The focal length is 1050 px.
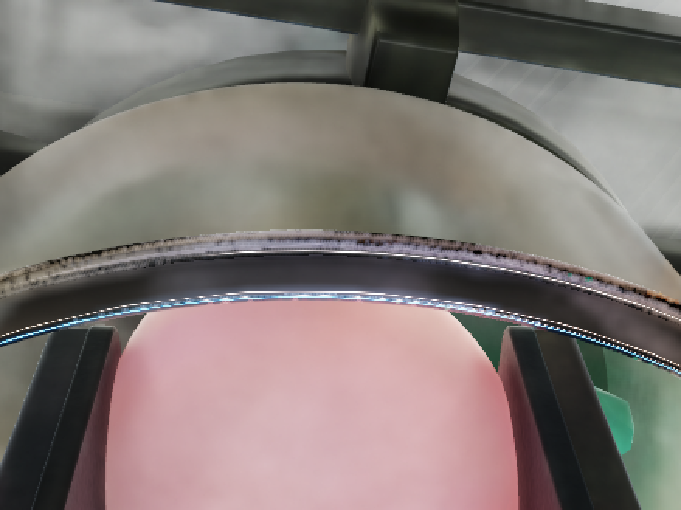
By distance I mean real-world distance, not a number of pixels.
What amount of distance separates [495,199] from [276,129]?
22 mm

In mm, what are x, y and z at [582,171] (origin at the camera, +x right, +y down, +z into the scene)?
(33, -11, 143)

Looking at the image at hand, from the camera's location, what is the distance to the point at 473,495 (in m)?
0.09

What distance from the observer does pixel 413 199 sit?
87 millimetres

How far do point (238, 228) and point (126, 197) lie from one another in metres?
0.01

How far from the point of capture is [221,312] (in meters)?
0.10

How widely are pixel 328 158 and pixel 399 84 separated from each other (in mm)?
38

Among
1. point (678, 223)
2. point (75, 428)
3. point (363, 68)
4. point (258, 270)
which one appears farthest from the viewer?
point (678, 223)

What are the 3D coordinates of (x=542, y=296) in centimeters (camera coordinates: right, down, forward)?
(1.3, 0.3, 7.0)

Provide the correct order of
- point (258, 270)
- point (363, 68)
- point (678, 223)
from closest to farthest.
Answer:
point (258, 270) < point (363, 68) < point (678, 223)

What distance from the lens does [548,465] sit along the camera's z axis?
89 mm

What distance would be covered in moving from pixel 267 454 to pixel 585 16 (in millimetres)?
79

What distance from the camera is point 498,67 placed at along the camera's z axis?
0.489 feet

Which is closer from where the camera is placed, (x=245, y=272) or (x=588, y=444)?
(x=245, y=272)

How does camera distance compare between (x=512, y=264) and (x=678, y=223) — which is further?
(x=678, y=223)

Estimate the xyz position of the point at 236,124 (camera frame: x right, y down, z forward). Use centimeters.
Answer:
(-1.0, -1.3, 10.2)

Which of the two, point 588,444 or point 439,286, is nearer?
point 439,286

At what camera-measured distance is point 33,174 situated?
10.7 centimetres

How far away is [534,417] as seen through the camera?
9.5 cm

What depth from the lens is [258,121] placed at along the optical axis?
10.3 cm

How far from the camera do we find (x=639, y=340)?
0.07 meters

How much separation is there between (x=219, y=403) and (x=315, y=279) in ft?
0.09
